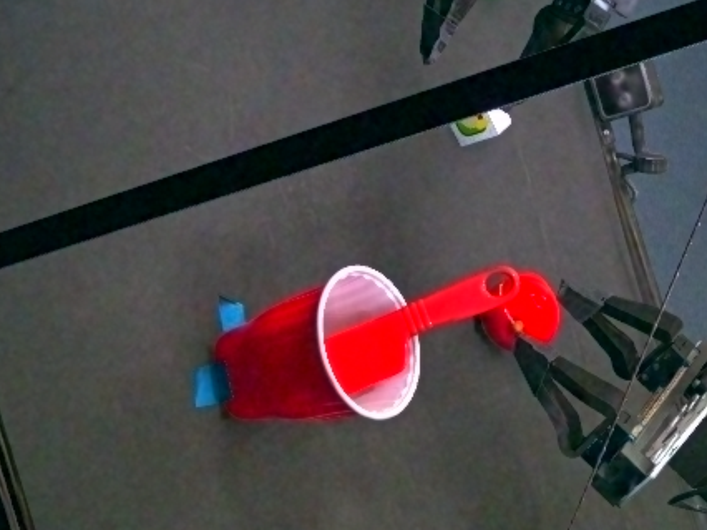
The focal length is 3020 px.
i need the depth for the spot at column 646, row 260
(in m) Answer: approx. 2.39 meters
distance from camera to the spot at column 306, row 258 (m)? Answer: approx. 2.07 meters
Estimate the real-world distance between the red plastic cup at column 266, row 386 and the spot at column 306, row 258. (in m) Answer: approx. 0.16 meters
distance camera the red plastic cup at column 266, row 386
(in m) Answer: approx. 1.94 meters
